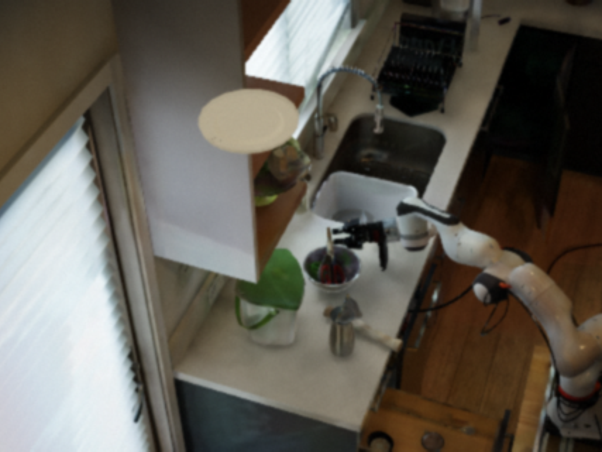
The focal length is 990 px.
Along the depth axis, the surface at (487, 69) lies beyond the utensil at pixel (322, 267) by 3 ft.
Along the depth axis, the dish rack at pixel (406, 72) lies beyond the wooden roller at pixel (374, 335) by 3 ft.
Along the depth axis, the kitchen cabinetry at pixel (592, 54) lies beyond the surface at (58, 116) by 8 ft.
